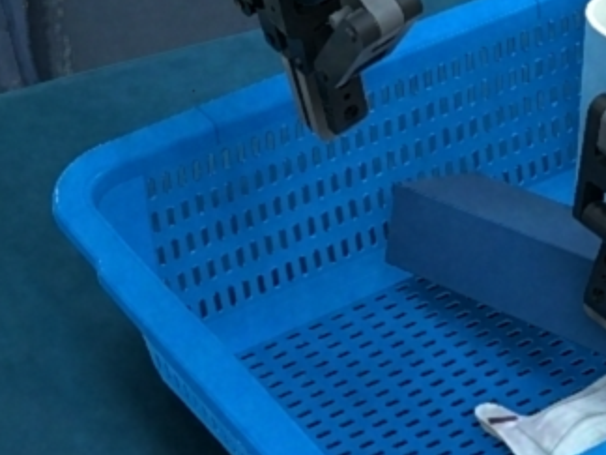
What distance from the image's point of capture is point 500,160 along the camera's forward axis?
1.076 meters

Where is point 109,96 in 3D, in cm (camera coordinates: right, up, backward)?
(-9.9, 6.7, -116.5)

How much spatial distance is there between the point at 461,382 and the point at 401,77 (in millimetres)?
139

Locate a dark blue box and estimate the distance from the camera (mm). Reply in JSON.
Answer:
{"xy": [440, 236], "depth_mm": 1007}

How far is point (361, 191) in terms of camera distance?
1039 millimetres

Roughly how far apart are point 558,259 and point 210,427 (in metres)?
0.161

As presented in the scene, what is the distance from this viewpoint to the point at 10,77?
1.401 meters

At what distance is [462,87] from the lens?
104.8 cm

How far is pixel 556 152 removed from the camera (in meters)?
1.133

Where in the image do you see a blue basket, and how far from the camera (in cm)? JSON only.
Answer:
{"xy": [274, 452], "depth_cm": 82.5}

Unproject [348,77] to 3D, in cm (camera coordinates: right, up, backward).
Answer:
(1.6, 5.1, -77.9)

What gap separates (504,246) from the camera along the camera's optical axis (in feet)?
3.207

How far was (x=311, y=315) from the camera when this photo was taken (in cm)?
103.3

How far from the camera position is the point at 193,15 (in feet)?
4.535
